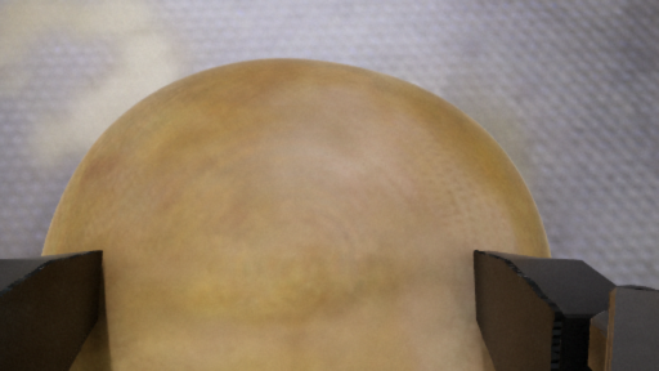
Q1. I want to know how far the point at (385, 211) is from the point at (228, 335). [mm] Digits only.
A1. 36

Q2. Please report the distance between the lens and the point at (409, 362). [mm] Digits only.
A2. 124

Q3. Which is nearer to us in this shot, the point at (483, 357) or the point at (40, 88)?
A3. point at (483, 357)

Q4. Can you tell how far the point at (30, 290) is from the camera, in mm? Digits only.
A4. 101

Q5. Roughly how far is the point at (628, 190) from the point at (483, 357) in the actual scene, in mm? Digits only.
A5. 79

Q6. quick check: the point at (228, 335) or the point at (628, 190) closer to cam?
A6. point at (228, 335)

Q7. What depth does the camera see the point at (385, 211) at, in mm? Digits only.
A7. 127

